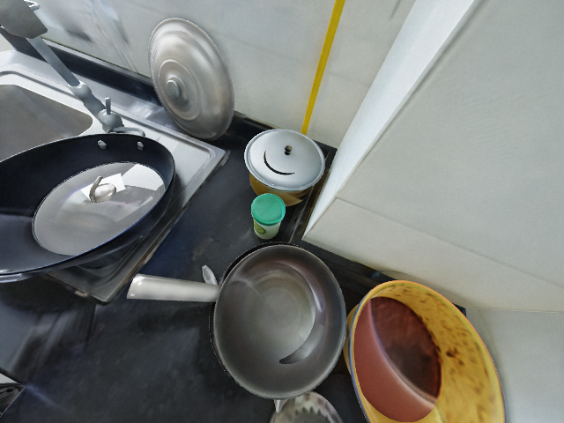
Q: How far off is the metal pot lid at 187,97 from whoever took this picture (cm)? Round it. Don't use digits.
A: thirty-eight centimetres
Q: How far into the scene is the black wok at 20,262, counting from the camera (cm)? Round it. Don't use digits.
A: twenty-eight centimetres
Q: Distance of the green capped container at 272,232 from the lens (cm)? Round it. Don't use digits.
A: thirty-five centimetres
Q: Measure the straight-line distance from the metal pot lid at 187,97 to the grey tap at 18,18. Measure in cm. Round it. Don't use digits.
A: twenty-four centimetres
